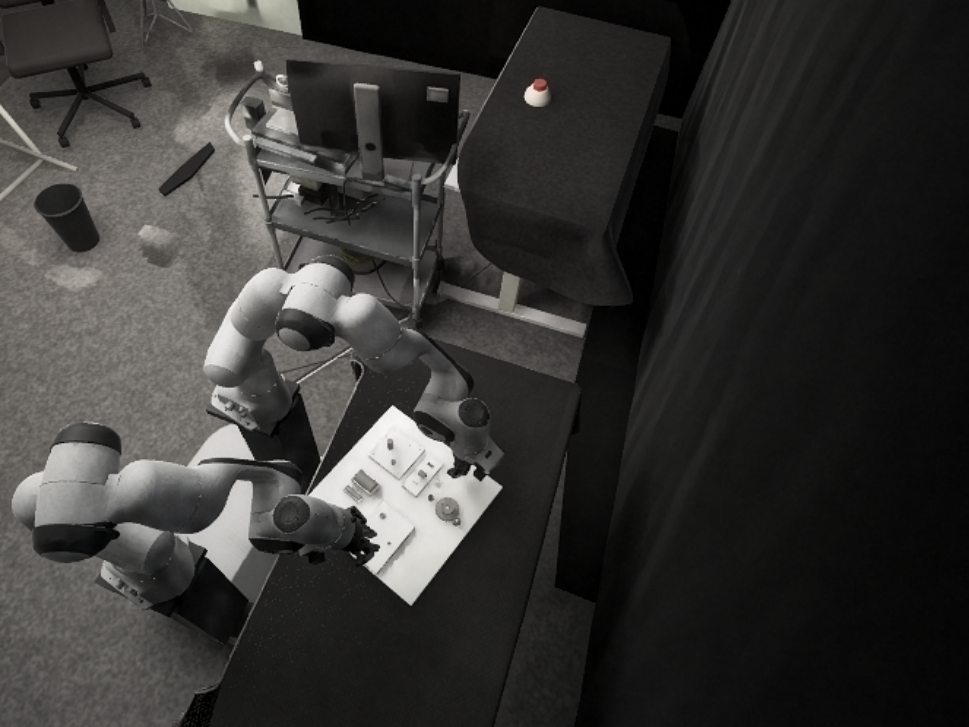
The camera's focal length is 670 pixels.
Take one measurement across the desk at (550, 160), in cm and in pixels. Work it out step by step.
Actual size ≈ 137.5 cm
Edges: (525, 321), (574, 14)
Size in the image = √((574 − 525)² + (321 − 14)²) = 311 px
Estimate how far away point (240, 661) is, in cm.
155.2
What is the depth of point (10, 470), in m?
2.618
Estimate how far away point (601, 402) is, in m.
2.807
